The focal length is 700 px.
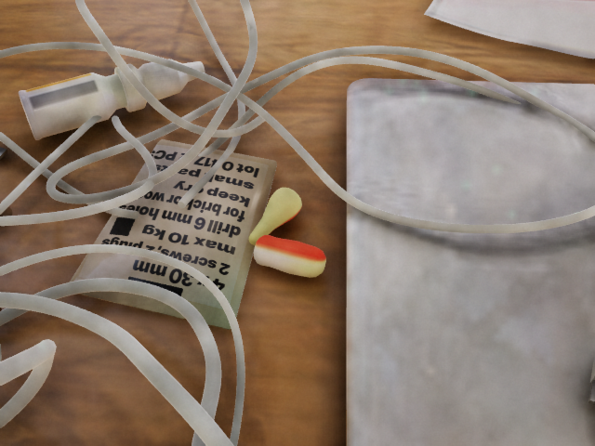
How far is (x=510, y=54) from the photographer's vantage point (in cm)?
33.2

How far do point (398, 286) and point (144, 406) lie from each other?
0.283ft

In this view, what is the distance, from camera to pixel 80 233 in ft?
0.84

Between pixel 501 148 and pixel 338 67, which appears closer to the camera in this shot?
pixel 501 148

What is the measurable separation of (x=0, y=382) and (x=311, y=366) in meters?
0.10

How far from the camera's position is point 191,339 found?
0.23 m

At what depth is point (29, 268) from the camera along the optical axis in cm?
24.6

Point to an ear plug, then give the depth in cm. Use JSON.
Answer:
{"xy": [271, 219], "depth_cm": 25.1}

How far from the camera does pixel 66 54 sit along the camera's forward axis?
13.11 inches

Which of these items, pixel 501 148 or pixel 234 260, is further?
pixel 501 148

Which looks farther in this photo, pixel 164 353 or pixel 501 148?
pixel 501 148

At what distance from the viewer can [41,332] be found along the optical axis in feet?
0.75

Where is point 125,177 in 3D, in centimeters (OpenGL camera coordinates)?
(-6.8, 1.8, -27.7)

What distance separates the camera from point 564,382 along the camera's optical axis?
0.20 meters

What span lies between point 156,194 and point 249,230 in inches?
1.55

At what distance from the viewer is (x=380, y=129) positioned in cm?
27.5

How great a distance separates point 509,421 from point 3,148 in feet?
0.71

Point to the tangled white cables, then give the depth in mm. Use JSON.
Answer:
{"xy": [119, 197], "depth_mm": 235}

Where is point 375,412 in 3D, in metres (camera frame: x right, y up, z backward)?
(0.022, -0.052, -0.195)
